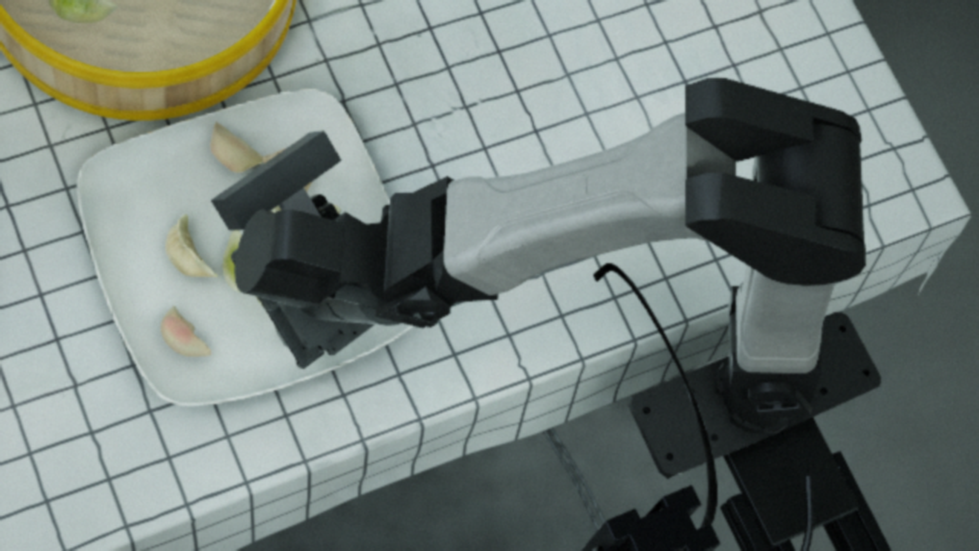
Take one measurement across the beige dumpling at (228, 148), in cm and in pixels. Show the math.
Physical size ≈ 4.1 cm
Opposite edges: (211, 135), (252, 166)
Apparent size = √((252 − 211)² + (166 − 135)²) = 51 px
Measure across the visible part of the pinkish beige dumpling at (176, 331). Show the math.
Physical size ≈ 4.1 cm
Opposite edges: (163, 317), (200, 356)
Apparent size = √((200 − 163)² + (356 − 317)²) = 54 px
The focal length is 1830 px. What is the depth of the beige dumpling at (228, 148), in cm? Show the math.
Depth = focal length × physical size / apparent size = 1830 × 4.1 / 51 = 147.1 cm
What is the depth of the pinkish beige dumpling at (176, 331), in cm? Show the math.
Depth = focal length × physical size / apparent size = 1830 × 4.1 / 54 = 138.9 cm
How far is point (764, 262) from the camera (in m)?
1.076
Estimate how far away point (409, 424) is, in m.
1.417
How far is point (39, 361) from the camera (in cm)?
139.3
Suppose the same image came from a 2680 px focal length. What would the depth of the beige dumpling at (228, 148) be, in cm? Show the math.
Depth = focal length × physical size / apparent size = 2680 × 4.1 / 51 = 215.5 cm
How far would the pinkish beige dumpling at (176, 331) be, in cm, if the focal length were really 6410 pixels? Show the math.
Depth = focal length × physical size / apparent size = 6410 × 4.1 / 54 = 486.7 cm
